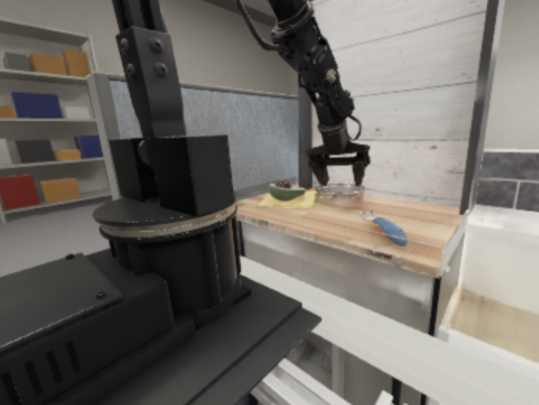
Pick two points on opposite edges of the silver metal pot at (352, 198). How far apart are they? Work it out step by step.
True span: about 8.9 cm
Opposite edges: (315, 194), (362, 194)
Apparent span = 362 - 315 = 47 px
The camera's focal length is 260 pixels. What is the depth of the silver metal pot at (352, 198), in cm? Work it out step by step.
Distance from the camera = focal length * true span / apparent span = 260 * 8.9 / 47 = 49.2 cm
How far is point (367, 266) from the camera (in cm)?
34.5
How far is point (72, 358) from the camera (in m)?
0.125
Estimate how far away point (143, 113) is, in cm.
17.3
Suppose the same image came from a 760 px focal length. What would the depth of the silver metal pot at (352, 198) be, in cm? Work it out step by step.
Distance from the camera = focal length * true span / apparent span = 760 * 8.9 / 47 = 143.9 cm
